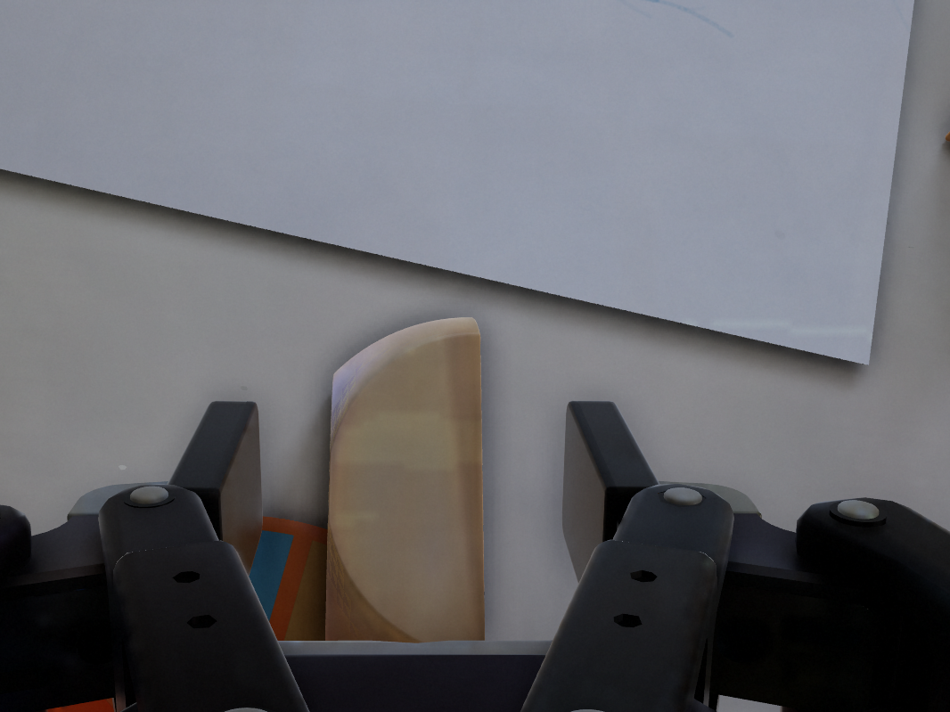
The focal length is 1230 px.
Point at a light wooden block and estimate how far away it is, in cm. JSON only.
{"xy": [400, 488], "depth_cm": 19.0}
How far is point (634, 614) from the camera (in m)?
0.106
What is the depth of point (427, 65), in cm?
24.0
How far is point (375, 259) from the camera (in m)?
0.229
